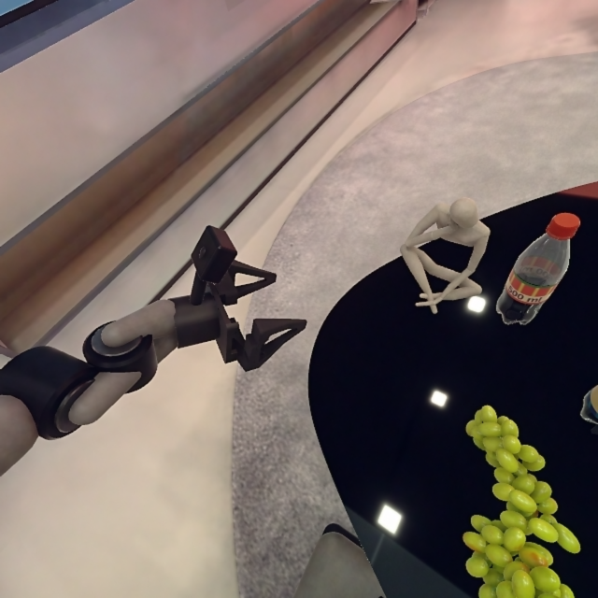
Q1. Which of point (x=176, y=222) and the green grapes at (x=505, y=455) is the camera farther from?
A1. Point (x=176, y=222)

Q2. am i right that point (x=254, y=384) is further from camera than the cola bottle at (x=530, y=282)
Return a boolean.
A2. True

Q3. Next: point (x=133, y=38) or point (x=123, y=248), which is closer to the camera?
A3. Point (x=133, y=38)

Q4. depth from camera for point (x=67, y=465)
Give it in cm. Roughly is fine.
A4. Approx. 105cm

Q5. what depth is point (x=64, y=138) at
Give it in cm. Roughly is fine.
A5. Approx. 93cm

Q6. the depth at point (x=265, y=255)? Give it in cm. Roughly is fine.
A6. Approx. 140cm

Q7. Can you estimate how far the green grapes at (x=505, y=455) is from the cola bottle at (x=530, y=282)? Give it in cm. Roughly is fine.
A7. Approx. 25cm

